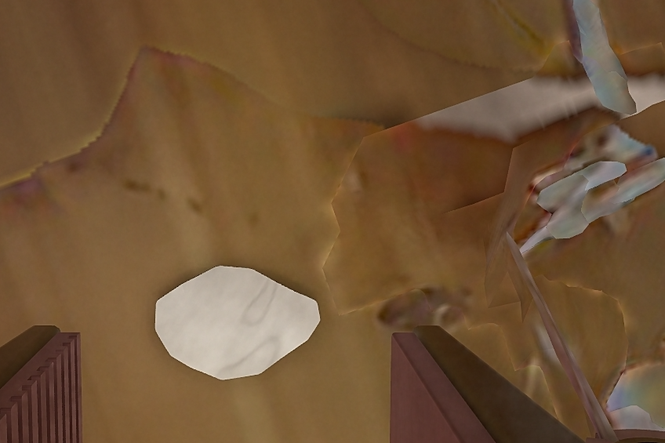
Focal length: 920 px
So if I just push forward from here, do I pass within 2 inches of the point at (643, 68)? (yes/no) No
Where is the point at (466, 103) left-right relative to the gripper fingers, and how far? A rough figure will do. 2 inches to the right
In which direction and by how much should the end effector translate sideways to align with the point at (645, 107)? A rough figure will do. 3 inches to the right
